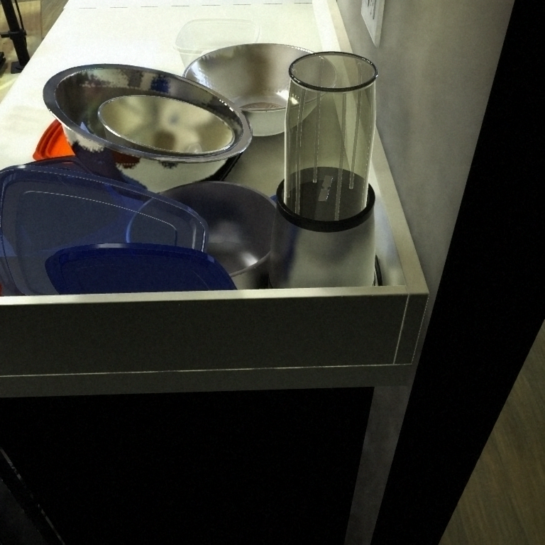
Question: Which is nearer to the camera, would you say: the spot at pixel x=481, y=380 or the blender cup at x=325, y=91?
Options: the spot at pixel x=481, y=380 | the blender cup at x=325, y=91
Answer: the blender cup at x=325, y=91

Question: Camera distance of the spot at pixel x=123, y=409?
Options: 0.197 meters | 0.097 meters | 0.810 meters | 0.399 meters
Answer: 0.810 meters

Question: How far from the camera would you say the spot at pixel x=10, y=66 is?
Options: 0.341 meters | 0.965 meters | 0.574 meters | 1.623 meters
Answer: 1.623 meters

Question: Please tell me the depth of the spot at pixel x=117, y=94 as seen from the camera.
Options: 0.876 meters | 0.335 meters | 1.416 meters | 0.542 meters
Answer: 0.876 meters

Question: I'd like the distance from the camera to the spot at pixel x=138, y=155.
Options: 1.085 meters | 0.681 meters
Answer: 0.681 meters

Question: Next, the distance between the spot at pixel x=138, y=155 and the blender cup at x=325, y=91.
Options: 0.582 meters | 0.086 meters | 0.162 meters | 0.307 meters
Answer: 0.307 meters

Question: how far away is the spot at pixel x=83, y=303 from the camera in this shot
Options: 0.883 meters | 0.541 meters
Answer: 0.541 meters

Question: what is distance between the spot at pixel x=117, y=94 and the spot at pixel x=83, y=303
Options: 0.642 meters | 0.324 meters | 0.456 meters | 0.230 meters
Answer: 0.456 meters

